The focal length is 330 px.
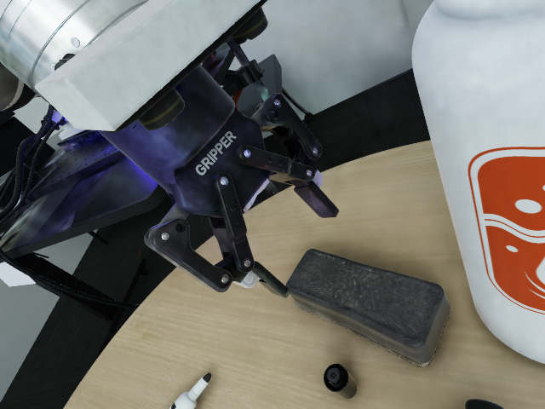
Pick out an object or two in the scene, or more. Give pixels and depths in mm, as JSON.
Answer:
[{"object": "black marker cap", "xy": [345, 386], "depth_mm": 221}]

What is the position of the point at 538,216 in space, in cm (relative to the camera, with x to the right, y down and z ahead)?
(9.2, 0.4, 11.2)

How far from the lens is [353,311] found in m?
0.246

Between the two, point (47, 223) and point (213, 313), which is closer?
point (213, 313)

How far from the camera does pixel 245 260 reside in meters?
0.218

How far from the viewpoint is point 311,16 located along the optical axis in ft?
5.226

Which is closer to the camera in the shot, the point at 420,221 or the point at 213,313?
the point at 420,221

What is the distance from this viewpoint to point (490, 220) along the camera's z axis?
130 mm

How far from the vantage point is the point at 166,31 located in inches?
4.37

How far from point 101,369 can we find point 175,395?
13.5 cm

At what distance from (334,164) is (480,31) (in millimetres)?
1464

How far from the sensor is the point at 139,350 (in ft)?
1.237

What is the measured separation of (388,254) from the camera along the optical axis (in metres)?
0.298

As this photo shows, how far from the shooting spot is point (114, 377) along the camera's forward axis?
14.48 inches

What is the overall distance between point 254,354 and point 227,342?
0.117ft

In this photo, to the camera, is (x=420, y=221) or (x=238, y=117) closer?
(x=238, y=117)

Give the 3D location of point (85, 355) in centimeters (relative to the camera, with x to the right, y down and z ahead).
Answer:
(-86.9, 70.3, 151.2)

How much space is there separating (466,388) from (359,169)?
24.6cm
